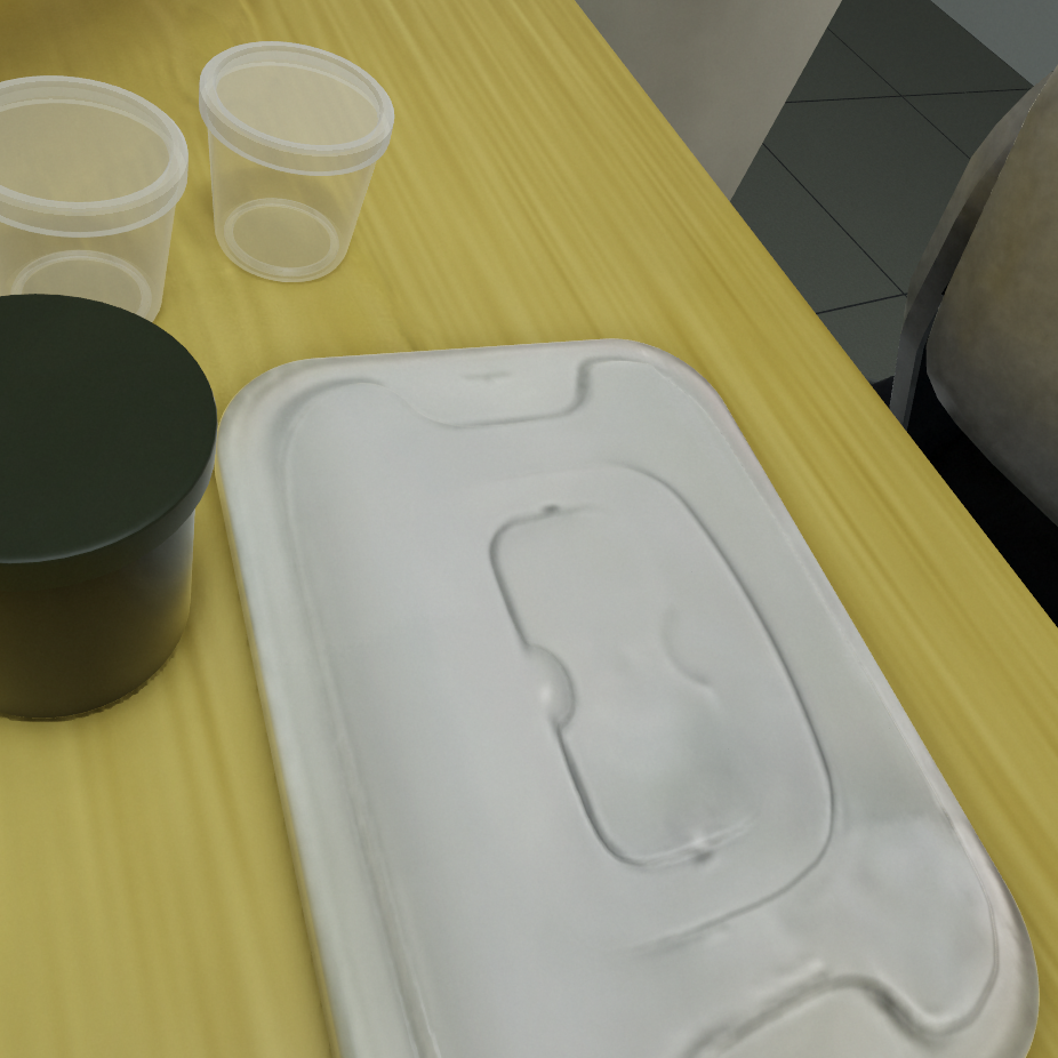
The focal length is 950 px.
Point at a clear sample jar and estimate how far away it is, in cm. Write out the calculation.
Pixel: (301, 182)
Edges: (296, 43), (296, 281)
Apparent size = 281 - 43 = 238 px
Actual size: about 7.4 cm
Depth = focal length * actual size / apparent size = 950 * 7.4 / 238 = 29.5 cm
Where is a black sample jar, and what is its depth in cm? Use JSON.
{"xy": [25, 502], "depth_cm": 16.0}
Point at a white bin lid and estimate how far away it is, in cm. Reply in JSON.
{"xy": [634, 655], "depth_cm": 24.7}
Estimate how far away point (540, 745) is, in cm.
22.4
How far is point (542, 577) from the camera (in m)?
0.255
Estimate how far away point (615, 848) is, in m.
0.215
